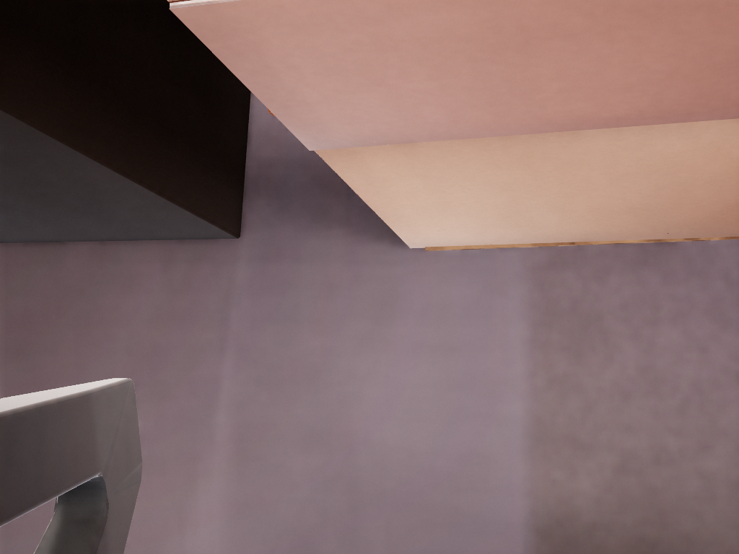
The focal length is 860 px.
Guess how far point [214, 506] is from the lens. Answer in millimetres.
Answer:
1255 mm
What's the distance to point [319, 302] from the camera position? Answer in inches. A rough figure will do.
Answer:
50 in
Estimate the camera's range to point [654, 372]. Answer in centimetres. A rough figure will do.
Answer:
113 cm
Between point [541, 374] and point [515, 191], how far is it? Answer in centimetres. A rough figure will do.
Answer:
32 cm
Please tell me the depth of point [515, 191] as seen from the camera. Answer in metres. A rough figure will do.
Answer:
0.94 m
